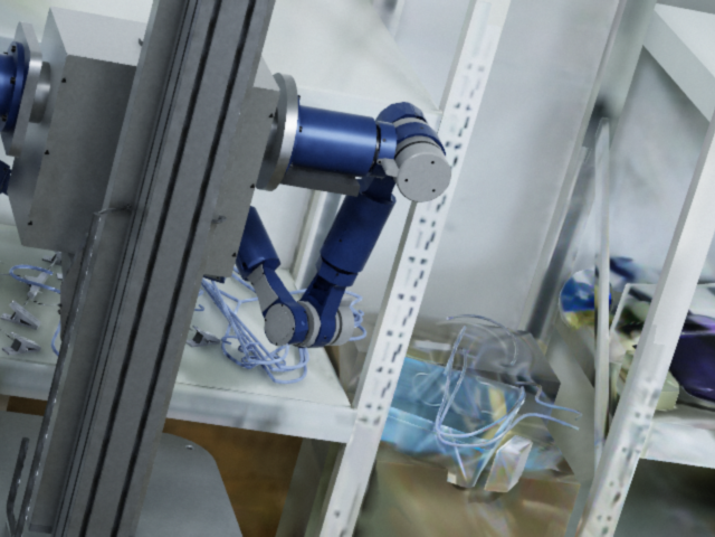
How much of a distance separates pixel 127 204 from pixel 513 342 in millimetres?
1256

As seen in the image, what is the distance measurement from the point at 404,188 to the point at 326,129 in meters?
0.13

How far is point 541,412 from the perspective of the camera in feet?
14.98

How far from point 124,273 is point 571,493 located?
1.08 m

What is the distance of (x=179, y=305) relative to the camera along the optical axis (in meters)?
3.52

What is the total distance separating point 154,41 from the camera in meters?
3.45

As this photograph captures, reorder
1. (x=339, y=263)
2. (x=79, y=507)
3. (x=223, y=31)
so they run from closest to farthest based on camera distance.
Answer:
(x=223, y=31) → (x=79, y=507) → (x=339, y=263)

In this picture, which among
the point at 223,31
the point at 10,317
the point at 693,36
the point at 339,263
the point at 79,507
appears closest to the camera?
the point at 223,31

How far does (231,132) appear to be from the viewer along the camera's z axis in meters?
3.44

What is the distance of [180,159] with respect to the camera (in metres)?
3.45

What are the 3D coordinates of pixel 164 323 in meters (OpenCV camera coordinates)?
(-0.237, 0.068, 3.523)

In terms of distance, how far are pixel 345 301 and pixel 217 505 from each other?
336 millimetres

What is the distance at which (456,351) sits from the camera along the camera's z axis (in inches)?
179.28

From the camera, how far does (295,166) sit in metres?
3.77

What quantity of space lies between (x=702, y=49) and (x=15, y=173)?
118.5cm

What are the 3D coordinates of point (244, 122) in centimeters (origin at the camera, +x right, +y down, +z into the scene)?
(-14.4, -18.6, 365.0)

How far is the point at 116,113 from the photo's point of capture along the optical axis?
360.7 centimetres

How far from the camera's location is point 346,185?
12.392 feet

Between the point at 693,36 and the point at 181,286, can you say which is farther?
the point at 693,36

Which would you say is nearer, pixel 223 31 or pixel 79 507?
pixel 223 31

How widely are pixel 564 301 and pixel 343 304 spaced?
28.74 inches

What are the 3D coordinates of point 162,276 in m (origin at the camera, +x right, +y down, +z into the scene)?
(-0.238, 0.010, 3.495)
